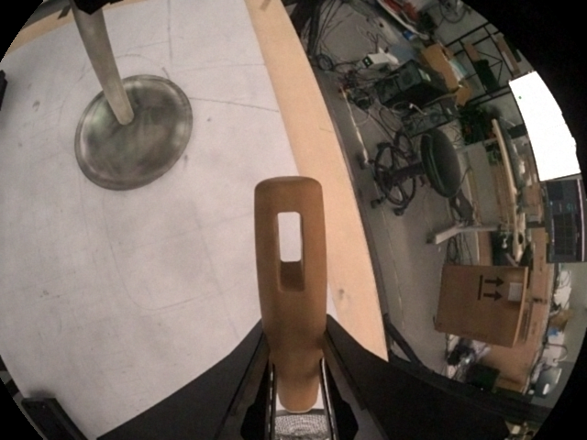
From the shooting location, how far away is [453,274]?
1325mm

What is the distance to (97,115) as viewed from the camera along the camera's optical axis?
16.4cm

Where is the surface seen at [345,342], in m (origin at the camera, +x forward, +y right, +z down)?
(0.063, 0.016, 0.038)

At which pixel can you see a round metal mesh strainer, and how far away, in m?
(294,357), 0.071 m

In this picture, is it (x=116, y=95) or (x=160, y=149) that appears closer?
(x=116, y=95)

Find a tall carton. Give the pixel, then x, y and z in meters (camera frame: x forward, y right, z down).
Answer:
(485, 311), at (1.031, 1.241, 0.589)

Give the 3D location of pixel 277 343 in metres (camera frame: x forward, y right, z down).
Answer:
(0.069, -0.005, 0.041)

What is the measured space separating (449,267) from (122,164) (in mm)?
1800

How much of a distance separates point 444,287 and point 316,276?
1.777 m

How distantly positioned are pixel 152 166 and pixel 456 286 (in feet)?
5.786

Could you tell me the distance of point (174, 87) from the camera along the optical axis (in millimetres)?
215

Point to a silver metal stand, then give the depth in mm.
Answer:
(127,132), 178 mm

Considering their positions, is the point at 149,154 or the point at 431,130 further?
the point at 431,130

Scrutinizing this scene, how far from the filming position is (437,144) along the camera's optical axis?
781 mm

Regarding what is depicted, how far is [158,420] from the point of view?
0.083ft

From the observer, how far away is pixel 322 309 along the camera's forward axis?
0.220 feet

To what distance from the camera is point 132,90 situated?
181 mm

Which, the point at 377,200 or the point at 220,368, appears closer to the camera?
the point at 220,368

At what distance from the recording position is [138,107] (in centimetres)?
18.2

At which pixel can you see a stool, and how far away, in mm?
(437, 151), 773 mm

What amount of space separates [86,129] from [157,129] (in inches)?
3.53
